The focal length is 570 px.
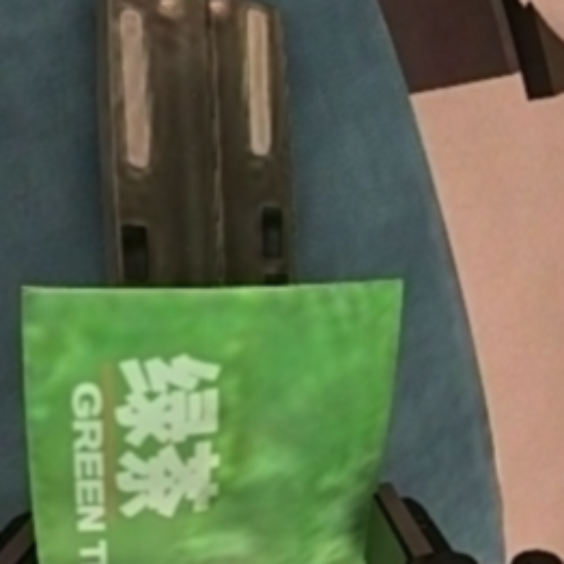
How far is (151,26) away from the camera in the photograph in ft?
0.47

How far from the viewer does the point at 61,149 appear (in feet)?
0.50

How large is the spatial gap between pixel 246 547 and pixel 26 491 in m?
0.08

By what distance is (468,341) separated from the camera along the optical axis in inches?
10.06

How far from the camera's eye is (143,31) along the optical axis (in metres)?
0.14

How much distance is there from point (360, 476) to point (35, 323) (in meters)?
0.09

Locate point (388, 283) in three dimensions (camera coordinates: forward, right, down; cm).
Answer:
(13.6, 2.5, 0.1)

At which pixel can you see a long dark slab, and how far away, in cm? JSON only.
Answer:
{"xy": [186, 80], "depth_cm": 15.2}

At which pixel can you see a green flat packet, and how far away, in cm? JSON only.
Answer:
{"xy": [147, 522], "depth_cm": 11.5}

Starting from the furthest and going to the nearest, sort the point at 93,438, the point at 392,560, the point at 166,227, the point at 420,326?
1. the point at 420,326
2. the point at 166,227
3. the point at 392,560
4. the point at 93,438

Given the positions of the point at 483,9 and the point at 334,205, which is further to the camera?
the point at 483,9

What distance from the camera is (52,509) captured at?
0.11 meters

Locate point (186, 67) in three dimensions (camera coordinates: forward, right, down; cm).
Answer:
(15.2, -2.7, -6.0)

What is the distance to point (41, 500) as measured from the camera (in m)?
0.10

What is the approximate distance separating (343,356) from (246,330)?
27 mm

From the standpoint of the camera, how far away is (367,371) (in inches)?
5.42

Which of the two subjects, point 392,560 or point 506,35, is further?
point 506,35

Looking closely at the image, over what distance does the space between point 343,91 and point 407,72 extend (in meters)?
0.13

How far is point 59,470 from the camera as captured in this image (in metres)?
0.11
